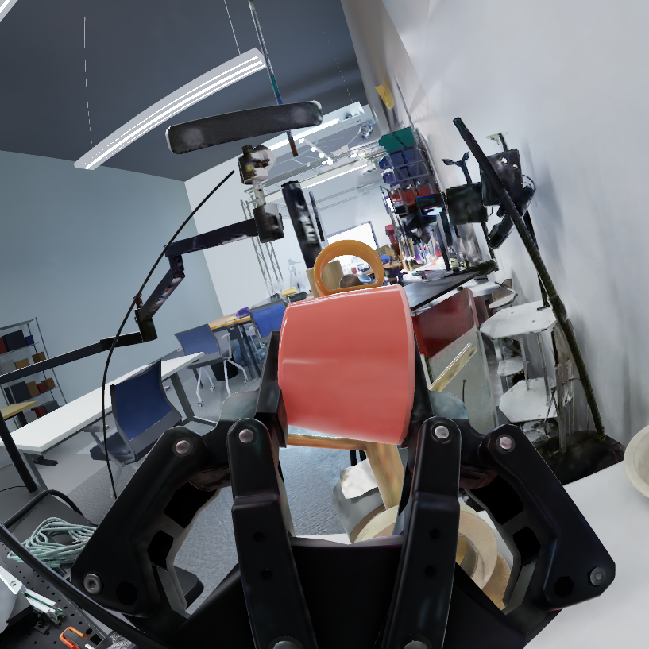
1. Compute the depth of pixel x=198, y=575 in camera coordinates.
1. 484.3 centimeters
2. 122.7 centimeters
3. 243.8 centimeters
2
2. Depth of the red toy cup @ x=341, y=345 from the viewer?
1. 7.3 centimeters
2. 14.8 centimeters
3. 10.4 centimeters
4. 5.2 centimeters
3
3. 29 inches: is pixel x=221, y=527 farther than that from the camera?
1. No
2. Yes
2
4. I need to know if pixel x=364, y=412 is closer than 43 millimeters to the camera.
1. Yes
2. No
2
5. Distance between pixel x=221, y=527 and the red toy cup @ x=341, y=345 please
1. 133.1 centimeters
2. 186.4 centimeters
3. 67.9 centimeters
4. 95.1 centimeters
2
